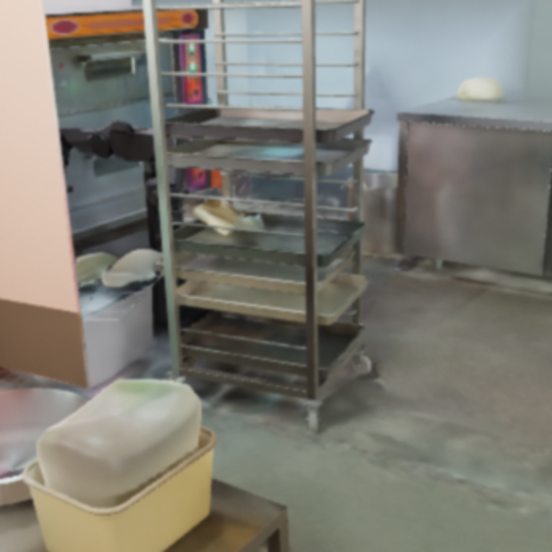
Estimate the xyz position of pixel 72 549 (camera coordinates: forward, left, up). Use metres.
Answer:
(1.818, 0.456, -0.612)

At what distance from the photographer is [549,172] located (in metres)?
3.567

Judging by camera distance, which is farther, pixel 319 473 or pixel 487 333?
pixel 487 333

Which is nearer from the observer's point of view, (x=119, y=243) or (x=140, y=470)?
(x=140, y=470)

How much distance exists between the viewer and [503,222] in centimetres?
374.2

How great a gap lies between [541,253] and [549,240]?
0.214ft

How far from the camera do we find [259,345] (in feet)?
9.603

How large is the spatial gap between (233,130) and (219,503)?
3.630 feet

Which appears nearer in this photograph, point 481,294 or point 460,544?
point 460,544

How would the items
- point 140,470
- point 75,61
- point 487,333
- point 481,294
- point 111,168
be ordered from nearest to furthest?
point 140,470 → point 487,333 → point 481,294 → point 75,61 → point 111,168

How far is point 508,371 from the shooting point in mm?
3042

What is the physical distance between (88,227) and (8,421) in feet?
6.714

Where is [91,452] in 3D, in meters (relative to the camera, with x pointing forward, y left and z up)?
(1.714, 0.388, -0.371)

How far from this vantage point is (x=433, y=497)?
2.302m

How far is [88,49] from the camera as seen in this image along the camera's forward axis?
4159 mm

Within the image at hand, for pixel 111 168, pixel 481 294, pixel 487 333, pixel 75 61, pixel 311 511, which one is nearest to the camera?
pixel 311 511

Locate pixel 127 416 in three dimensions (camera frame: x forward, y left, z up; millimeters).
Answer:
(1861, 337, -319)

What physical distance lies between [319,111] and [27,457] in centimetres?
143.9

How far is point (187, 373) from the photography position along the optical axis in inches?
111.15

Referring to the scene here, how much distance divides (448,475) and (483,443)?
22.3 cm

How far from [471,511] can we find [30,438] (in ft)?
4.147

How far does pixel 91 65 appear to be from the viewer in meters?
4.203

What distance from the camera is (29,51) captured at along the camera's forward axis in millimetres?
2532
